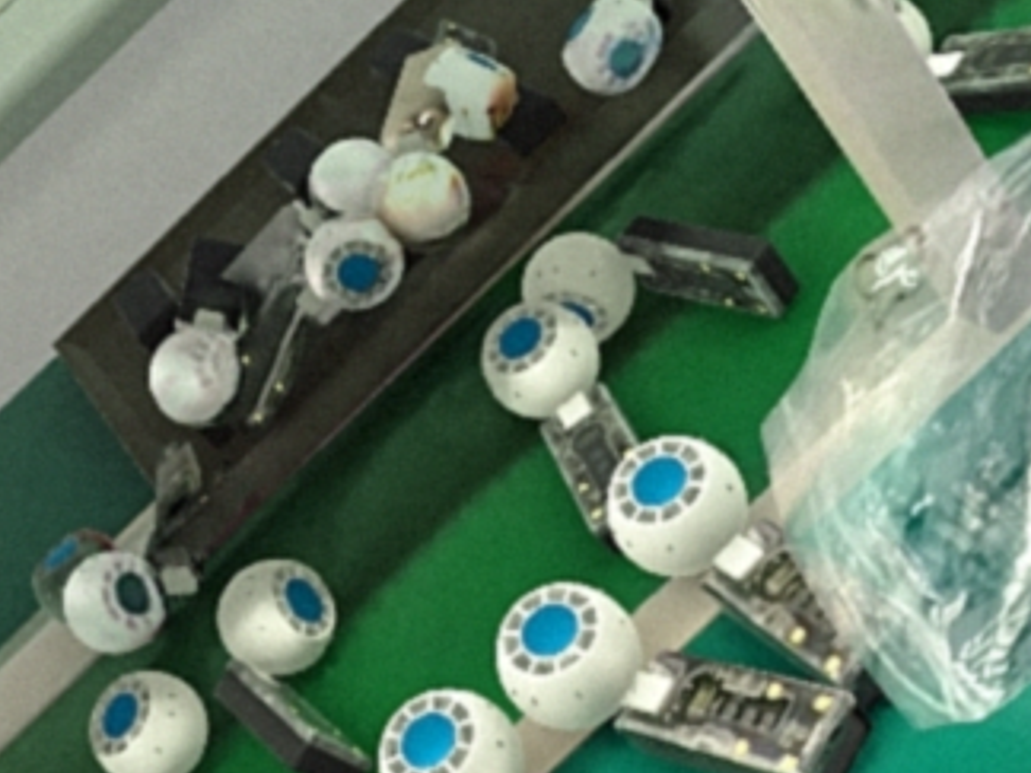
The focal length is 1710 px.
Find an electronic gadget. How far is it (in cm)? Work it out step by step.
Position in the image: (727, 707)
Edge pixels: (499, 627), (849, 770)
Size in the image = sqrt((849 - 499)^2 + (770 - 627)^2) = 378 px
Physical size: about 16.7 cm
Distance = focal length * physical size / size in the image = 1710 * 16.7 / 378 = 75.5 cm
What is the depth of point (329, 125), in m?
1.44
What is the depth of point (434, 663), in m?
0.91
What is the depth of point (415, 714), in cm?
77.6
